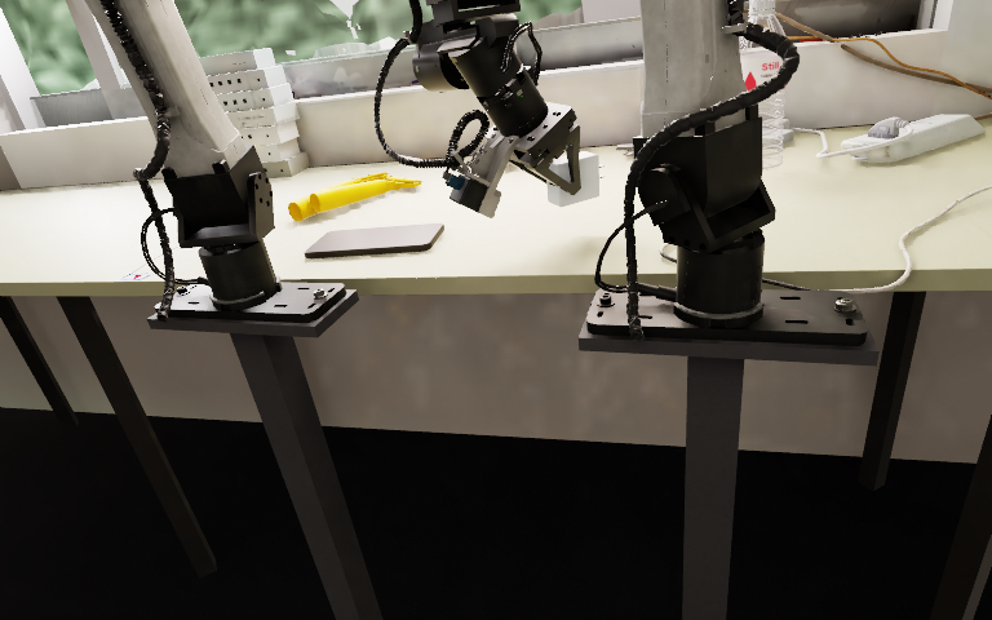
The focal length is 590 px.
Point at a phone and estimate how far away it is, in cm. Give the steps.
Location: (380, 244)
Edge pixels: (310, 245), (438, 236)
Apparent size = √((438 - 310)² + (245 - 236)²) = 128 px
Physical size ≈ 17.4 cm
Depth = focal length · physical size / apparent size = 590 · 17.4 / 128 = 80.2 cm
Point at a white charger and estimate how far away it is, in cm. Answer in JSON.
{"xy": [554, 194], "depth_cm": 68.7}
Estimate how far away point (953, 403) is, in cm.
122.6
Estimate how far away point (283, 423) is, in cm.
66.7
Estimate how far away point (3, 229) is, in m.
1.15
